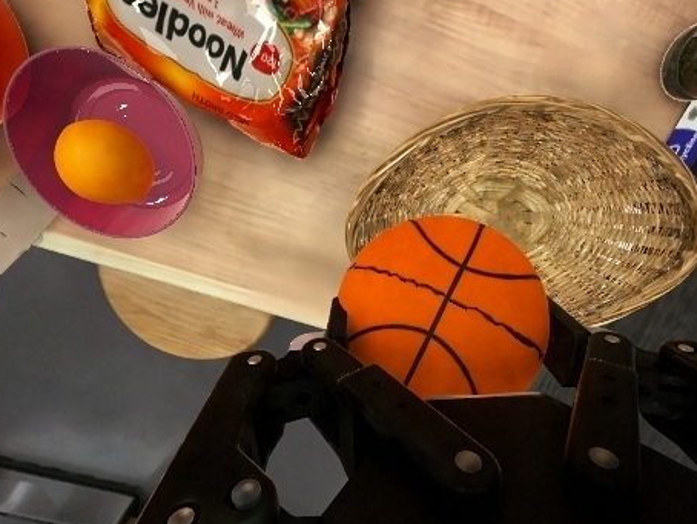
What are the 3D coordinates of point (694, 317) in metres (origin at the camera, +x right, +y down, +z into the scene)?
(1.387, 0.224, 1.355)

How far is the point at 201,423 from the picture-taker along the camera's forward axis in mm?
82

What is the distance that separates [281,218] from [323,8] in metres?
0.149

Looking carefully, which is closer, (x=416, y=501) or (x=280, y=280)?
(x=416, y=501)

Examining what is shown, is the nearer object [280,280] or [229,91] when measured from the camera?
[229,91]

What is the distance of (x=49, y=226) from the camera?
13.09 inches

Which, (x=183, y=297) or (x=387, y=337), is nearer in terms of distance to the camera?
(x=387, y=337)

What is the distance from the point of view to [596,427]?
0.223ft

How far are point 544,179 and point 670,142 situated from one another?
24.88 inches

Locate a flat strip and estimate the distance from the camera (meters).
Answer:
(14, 218), 0.330 meters

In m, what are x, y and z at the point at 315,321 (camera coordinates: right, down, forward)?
(-0.031, 0.059, 0.347)

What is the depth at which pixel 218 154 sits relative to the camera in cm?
30.0

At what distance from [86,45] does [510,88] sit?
0.996 ft

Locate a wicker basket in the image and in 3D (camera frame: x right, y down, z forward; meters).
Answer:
(485,191), at (0.110, -0.055, 0.288)

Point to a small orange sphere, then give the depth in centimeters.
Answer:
[100, 165], 25.4 centimeters

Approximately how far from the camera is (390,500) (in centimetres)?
6.3

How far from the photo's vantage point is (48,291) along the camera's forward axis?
154.3 centimetres

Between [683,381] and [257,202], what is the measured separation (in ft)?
0.940

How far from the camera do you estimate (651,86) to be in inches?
10.20

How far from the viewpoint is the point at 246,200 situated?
31.1cm
